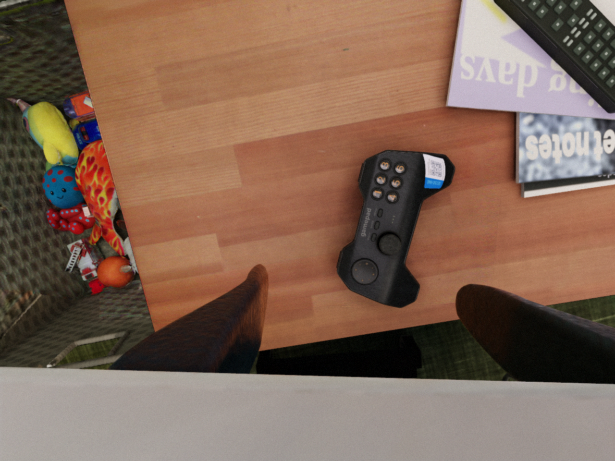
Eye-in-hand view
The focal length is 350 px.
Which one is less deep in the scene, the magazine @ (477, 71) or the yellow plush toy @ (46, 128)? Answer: The magazine.
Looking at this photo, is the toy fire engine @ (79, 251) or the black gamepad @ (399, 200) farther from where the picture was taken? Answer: The toy fire engine.
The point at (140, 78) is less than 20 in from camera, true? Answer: Yes.
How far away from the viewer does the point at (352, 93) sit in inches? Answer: 13.9 in.
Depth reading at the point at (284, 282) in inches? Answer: 15.4 in.
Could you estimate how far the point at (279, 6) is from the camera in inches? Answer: 13.4 in.
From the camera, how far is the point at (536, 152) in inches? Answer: 13.8 in.
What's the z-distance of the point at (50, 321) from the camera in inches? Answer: 28.8 in.
